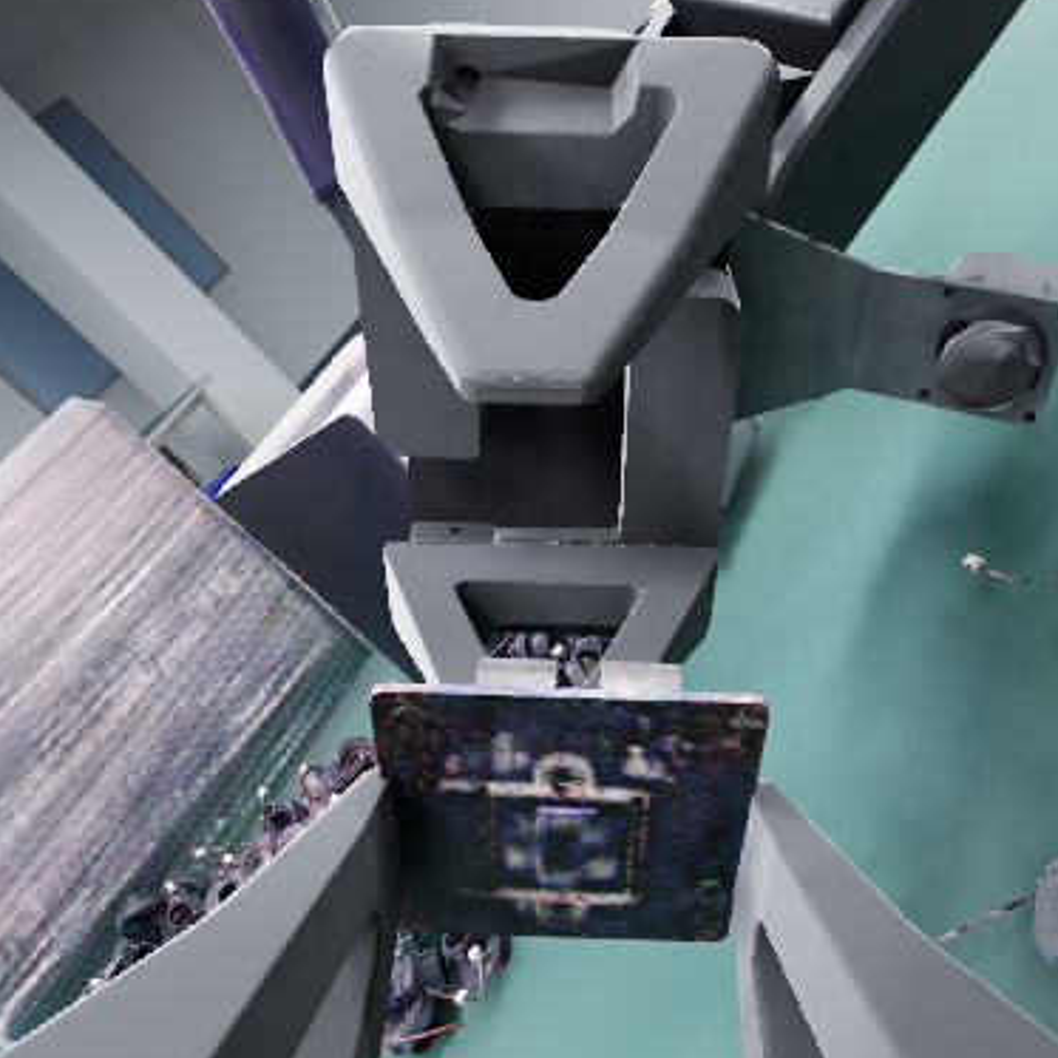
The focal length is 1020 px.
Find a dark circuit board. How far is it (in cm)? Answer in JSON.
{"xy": [509, 835], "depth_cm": 10.9}
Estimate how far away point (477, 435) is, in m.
0.196
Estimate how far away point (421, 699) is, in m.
0.097
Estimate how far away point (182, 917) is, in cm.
51.8
